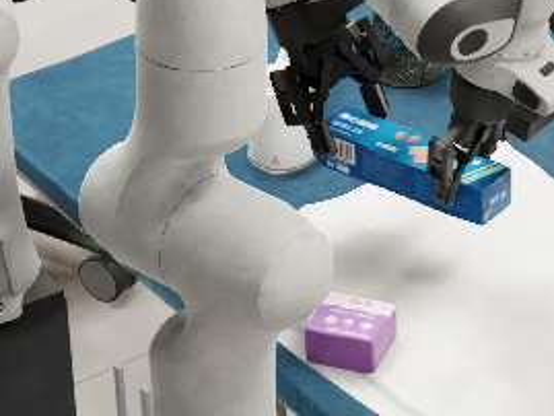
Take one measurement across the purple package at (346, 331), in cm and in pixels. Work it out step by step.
Real span: about 8.9 cm
Edges: (307, 324), (392, 341)
Span in pixels = sqrt((392 - 307)^2 + (341 - 324)^2) = 87 px
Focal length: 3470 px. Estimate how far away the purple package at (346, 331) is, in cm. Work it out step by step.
Distance = focal length * real span / span in pixels = 3470 * 8.9 / 87 = 355.0 cm
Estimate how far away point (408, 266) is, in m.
3.54
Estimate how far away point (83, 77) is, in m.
3.88
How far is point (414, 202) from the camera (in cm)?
363.9
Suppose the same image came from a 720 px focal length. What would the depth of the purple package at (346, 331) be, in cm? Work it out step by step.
Distance = focal length * real span / span in pixels = 720 * 8.9 / 87 = 73.7 cm
